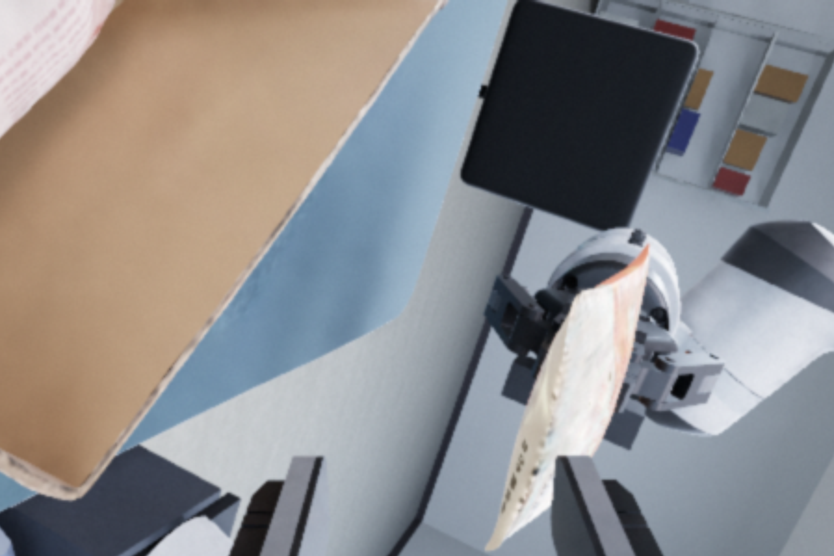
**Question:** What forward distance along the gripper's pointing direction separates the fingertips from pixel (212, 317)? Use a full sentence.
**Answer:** Only counting the approach direction, pixel (212, 317) is forward of the fingertip plane by 76 mm.

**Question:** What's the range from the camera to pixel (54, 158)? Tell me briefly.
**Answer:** The distance between the lens and pixel (54, 158) is 257 mm.

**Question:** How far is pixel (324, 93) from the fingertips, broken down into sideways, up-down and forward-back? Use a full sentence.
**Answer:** Using the gripper's own axes, the move from the fingertips to pixel (324, 93) is 42 mm left, 76 mm up and 151 mm forward.

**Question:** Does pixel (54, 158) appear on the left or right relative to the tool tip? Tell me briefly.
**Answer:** Measured against the claw, pixel (54, 158) lies left.

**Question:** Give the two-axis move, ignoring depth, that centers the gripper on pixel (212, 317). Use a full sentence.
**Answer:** The alignment correction needed for pixel (212, 317) in the gripper's own frame is 70 mm left and 13 mm up.

